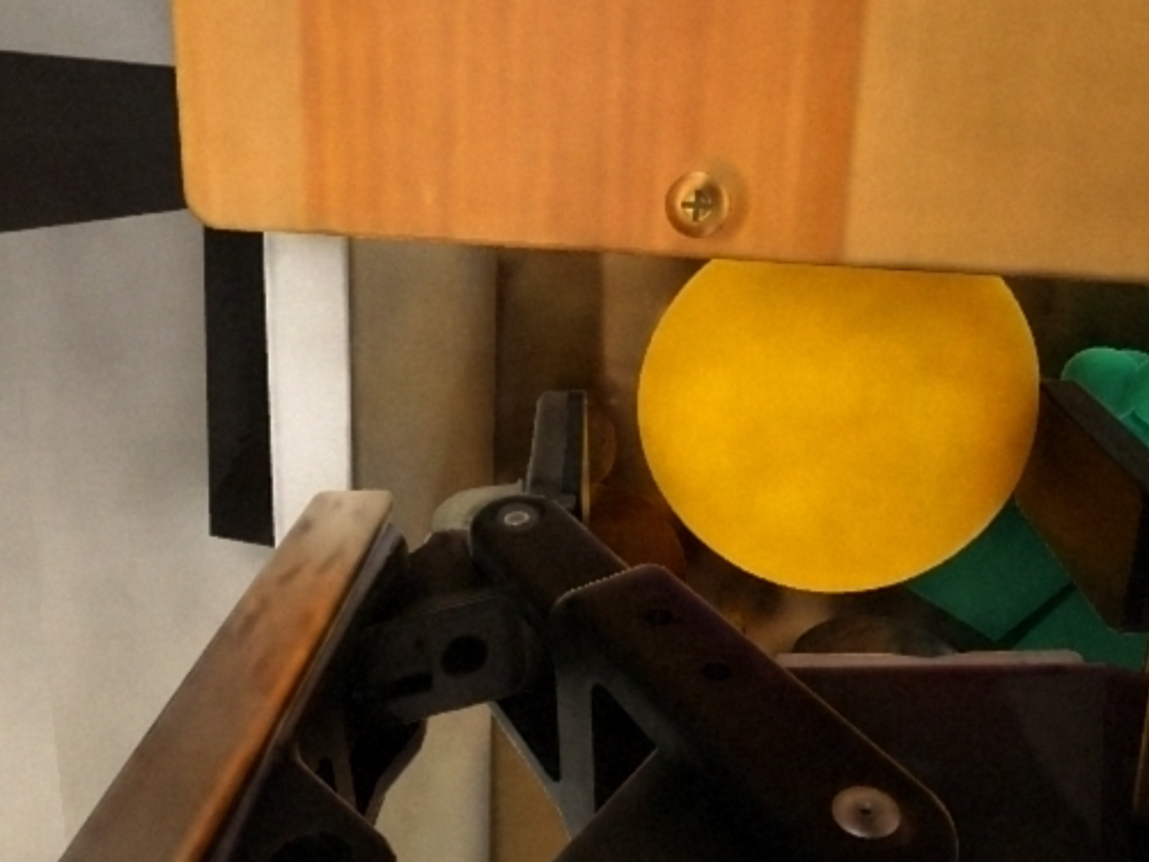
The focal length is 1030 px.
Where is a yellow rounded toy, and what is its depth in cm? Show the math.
Pixel: (852, 365)
Edge pixels: (637, 417), (1034, 441)
Size in the image = √((1034 - 637)² + (441 - 417)²) = 398 px
Real size ≈ 5.8 cm
Distance from the camera = focal length × real size / size in the image = 1030 × 5.8 / 398 = 15.0 cm
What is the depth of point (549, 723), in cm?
12.0
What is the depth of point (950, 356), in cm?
14.1
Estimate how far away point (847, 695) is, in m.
0.093
